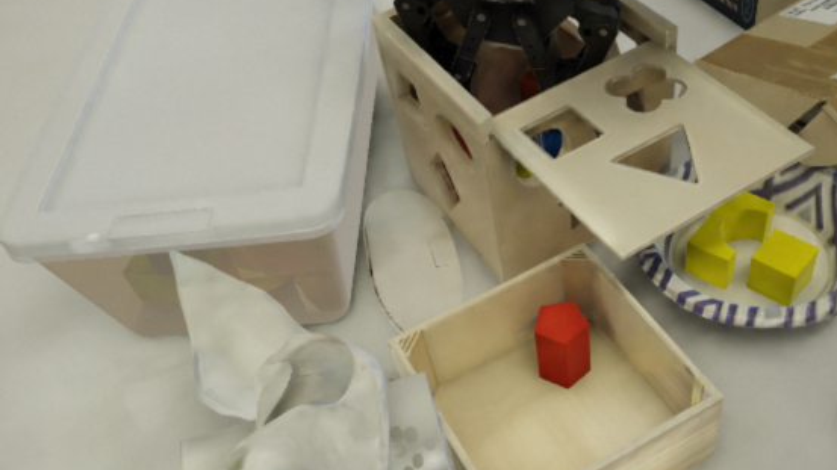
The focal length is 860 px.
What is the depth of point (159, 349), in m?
0.582
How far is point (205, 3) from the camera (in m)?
0.640
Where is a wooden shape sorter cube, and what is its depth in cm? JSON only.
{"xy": [639, 118], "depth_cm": 47.8}
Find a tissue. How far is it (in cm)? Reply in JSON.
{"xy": [336, 389], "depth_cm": 34.6}
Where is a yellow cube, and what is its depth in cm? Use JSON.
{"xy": [778, 281], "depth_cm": 52.9}
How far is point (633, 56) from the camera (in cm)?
51.6
